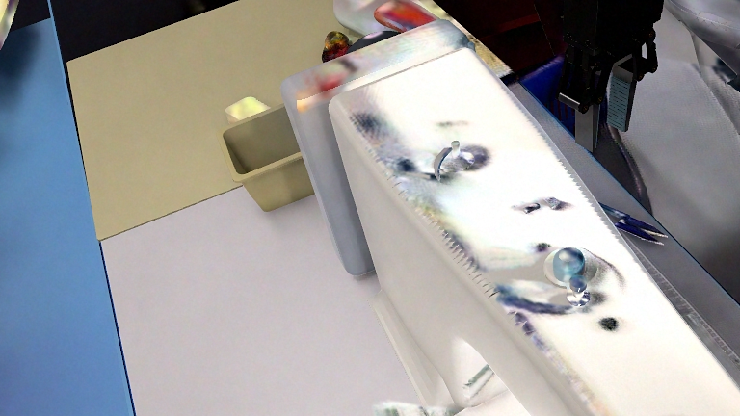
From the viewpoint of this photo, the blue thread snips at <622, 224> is 82.5 cm away.
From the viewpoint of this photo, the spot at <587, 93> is 77.9 cm away.
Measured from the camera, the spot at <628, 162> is 109.7 cm away.
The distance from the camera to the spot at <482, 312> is 52.2 cm.
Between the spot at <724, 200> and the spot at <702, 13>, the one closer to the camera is the spot at <724, 200>.
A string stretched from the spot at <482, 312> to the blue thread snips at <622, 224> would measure 35.7 cm.
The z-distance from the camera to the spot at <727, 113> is 108.5 cm.
